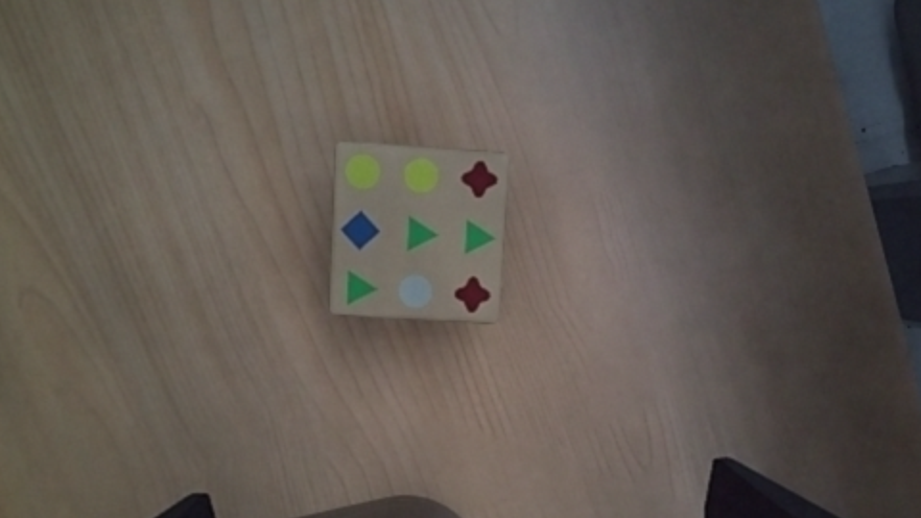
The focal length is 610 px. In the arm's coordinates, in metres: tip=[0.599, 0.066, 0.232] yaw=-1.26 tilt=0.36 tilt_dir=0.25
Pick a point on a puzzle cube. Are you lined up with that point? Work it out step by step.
Puzzle cube: pixel (415, 261)
Spot straight below the gripper: (454, 351)
Error right in the picture ~ -0.012 m
Error up in the picture ~ 0.041 m
Picture right, in the arm's axes = (cos(yaw), sin(yaw)) = (cos(-1.26), sin(-1.26)) = (0.306, -0.952)
Picture up, in the arm's axes = (-sin(yaw), cos(yaw)) = (0.952, 0.306)
Move = error right * picture right + error up * picture up = -0.012 * (0.306, -0.952) + 0.041 * (0.952, 0.306) = (0.035, 0.024) m
Goal = tip + move = (0.599, 0.066) + (0.035, 0.024) = (0.634, 0.090) m
Length of the move = sqrt(0.035**2 + 0.024**2) = 0.042 m
Lined up (within 0.02 m)? 0.042 >= 0.02, so no
